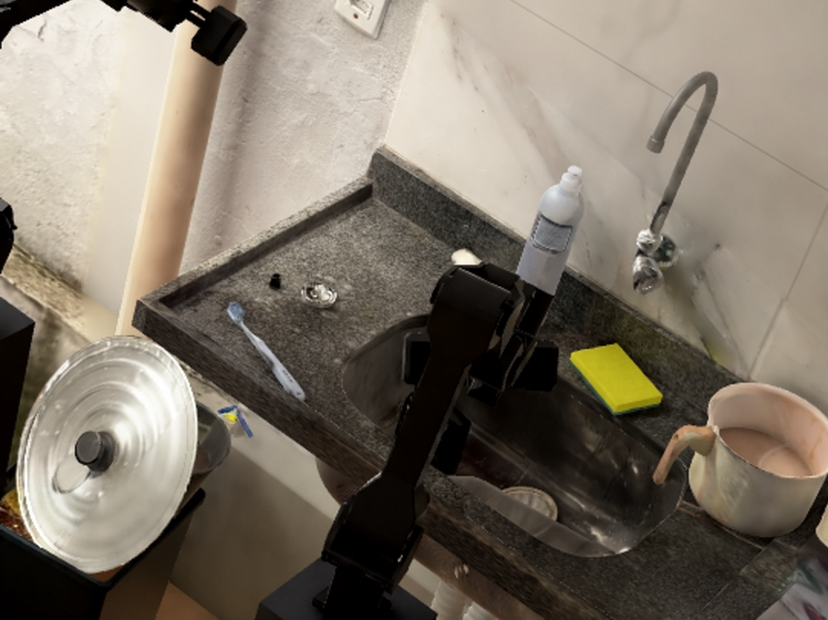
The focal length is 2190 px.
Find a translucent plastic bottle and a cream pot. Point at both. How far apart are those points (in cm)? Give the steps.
Translucent plastic bottle: at (542, 264), depth: about 277.1 cm
Cream pot: at (766, 476), depth: about 256.5 cm
Gap across the image: about 35.7 cm
Depth gap = 277.1 - 256.5 = 20.6 cm
Straight-line distance = sqrt(gap across the image^2 + depth gap^2) = sqrt(35.7^2 + 20.6^2) = 41.2 cm
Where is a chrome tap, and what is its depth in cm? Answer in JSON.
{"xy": [654, 277], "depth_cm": 266.9}
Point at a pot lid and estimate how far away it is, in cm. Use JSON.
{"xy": [88, 463], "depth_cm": 308.1}
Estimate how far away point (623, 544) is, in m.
2.797
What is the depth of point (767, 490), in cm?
257.6
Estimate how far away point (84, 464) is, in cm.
308.5
